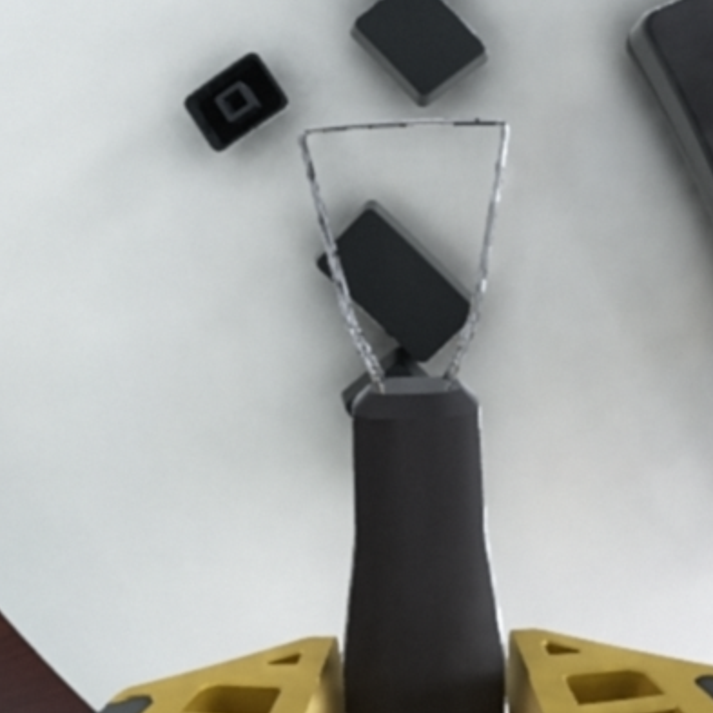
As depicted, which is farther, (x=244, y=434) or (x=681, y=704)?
(x=244, y=434)

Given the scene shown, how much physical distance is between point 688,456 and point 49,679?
1610 millimetres

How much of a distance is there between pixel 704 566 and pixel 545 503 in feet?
0.18

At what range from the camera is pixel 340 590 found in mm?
143

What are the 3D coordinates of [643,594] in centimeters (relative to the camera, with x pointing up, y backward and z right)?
(-6.4, -13.7, 7.9)

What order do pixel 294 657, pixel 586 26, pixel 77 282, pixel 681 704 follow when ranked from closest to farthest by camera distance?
pixel 681 704, pixel 294 657, pixel 586 26, pixel 77 282

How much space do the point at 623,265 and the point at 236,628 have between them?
13.8 cm

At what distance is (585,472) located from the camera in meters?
0.13

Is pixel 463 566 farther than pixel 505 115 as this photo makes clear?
No

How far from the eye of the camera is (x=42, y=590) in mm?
154

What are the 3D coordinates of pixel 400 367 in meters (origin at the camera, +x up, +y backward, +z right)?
(-0.002, -0.116, 0.009)

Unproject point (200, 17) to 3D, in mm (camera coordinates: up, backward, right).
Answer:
(72, -105, -33)

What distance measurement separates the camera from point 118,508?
0.464 feet

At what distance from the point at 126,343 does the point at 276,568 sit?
6.8cm

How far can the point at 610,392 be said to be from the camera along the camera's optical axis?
12.2cm

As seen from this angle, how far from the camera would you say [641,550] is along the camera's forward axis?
0.13 metres

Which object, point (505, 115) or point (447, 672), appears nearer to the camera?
point (447, 672)

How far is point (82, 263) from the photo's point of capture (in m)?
0.12

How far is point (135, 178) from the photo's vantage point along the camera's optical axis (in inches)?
4.58

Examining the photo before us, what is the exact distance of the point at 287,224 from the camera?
0.12 metres

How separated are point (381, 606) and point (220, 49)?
0.11 m

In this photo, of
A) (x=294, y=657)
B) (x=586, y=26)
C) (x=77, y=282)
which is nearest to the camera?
(x=294, y=657)
